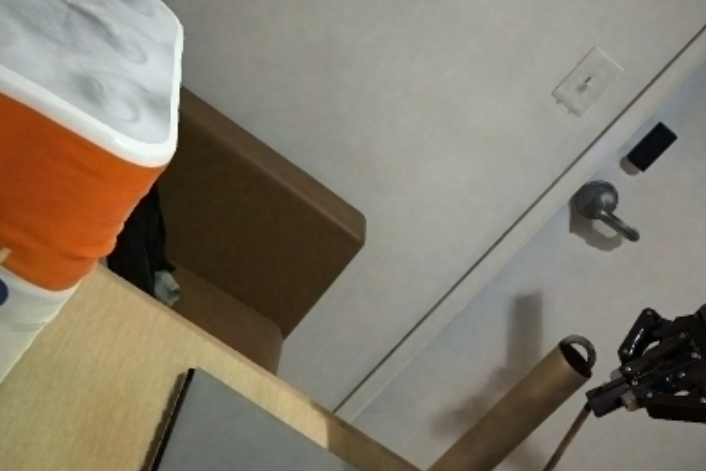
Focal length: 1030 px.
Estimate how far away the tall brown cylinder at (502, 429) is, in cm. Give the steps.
True span: about 4.8 cm
Edge pixels: (485, 411), (517, 445)
Span in pixels = sqrt((517 - 485)^2 + (445 - 411)^2) = 47 px
Distance = focal length * true span / span in pixels = 1030 * 4.8 / 47 = 105.2 cm
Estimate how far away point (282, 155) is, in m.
1.90
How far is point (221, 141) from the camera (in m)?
1.81
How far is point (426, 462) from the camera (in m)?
2.34
